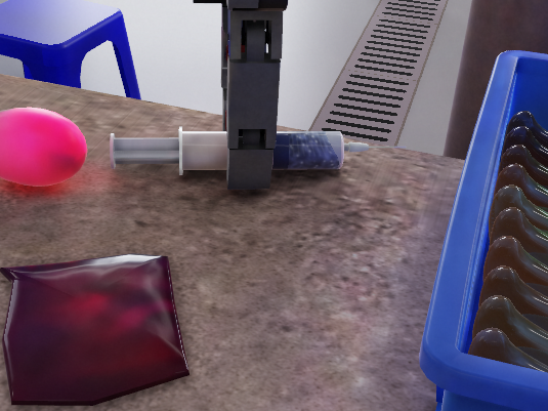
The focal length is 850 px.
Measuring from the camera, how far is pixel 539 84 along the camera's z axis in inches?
28.15

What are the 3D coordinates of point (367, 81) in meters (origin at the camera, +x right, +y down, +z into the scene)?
(0.279, -0.372, 2.570)

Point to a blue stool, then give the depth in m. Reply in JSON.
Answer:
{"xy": [46, 54], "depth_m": 1.682}

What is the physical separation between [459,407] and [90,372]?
0.716 ft

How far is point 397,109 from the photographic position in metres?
2.424

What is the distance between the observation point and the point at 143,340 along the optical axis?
0.531 m

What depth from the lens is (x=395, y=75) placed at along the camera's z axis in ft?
8.585

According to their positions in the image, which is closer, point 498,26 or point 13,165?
point 13,165

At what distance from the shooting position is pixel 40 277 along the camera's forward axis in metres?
0.578

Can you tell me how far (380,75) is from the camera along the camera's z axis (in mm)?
2613

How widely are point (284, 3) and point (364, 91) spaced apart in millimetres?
1954

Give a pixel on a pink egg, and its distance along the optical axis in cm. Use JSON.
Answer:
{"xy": [56, 155], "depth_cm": 65.5}

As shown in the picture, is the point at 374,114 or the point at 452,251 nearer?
the point at 452,251

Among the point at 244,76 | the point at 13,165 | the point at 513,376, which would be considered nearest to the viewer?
the point at 513,376

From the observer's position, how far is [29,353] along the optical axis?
1.696 feet

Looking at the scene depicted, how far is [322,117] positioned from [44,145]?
174.8cm

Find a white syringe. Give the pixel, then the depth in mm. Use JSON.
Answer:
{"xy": [210, 152], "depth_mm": 701}

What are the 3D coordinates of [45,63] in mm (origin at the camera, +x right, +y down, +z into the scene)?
(-455, -284, 1691)

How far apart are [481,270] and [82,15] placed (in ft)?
4.593

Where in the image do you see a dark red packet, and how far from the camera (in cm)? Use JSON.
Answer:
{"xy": [115, 304], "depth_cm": 55.8}

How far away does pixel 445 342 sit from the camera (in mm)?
410
